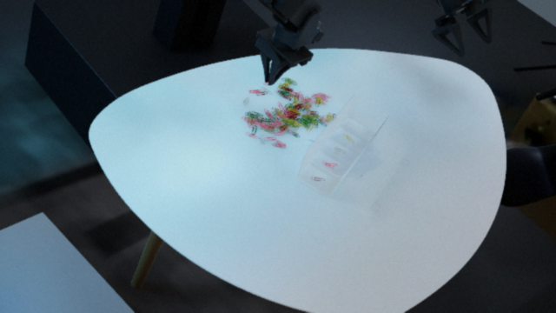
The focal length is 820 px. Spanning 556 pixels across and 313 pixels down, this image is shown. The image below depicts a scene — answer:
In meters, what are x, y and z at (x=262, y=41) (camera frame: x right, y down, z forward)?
(-0.029, -0.222, 1.572)

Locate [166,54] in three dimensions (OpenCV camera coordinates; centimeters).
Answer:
(-28.5, -26.1, 208.5)

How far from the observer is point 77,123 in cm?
206.5

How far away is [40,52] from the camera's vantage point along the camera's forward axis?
6.948 ft

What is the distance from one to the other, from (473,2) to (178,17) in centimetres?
71.7

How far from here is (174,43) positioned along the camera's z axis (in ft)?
6.855

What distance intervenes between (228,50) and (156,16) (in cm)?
21.5

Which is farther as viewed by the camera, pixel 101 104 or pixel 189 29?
pixel 189 29

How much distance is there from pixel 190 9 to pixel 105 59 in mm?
246

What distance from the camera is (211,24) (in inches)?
84.03

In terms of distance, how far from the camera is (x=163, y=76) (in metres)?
2.014

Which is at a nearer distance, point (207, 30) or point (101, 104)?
point (101, 104)

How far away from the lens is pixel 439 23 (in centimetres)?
182.7

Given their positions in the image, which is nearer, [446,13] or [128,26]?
[446,13]

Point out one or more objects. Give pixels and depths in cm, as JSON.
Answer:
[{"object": "clear plastic organizer", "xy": [370, 165], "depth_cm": 158.9}]

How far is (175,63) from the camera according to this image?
2.067 metres

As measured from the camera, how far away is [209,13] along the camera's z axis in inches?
82.61

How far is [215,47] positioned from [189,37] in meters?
0.073
